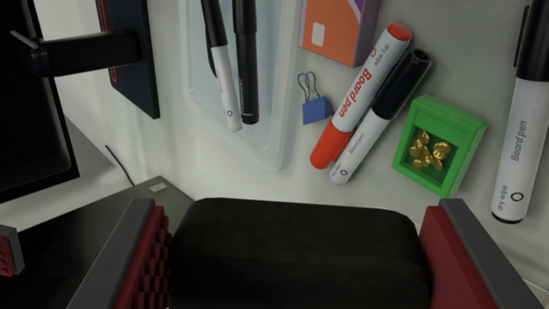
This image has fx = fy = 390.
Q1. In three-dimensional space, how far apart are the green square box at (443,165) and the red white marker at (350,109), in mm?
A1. 76

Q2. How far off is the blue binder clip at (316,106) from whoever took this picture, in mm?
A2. 325

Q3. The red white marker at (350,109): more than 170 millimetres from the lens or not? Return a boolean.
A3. true

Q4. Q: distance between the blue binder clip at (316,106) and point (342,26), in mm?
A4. 76

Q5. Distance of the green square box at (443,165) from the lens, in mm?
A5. 244

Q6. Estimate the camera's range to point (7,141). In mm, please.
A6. 554

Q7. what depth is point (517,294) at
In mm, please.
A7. 64

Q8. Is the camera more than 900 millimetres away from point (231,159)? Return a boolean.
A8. false

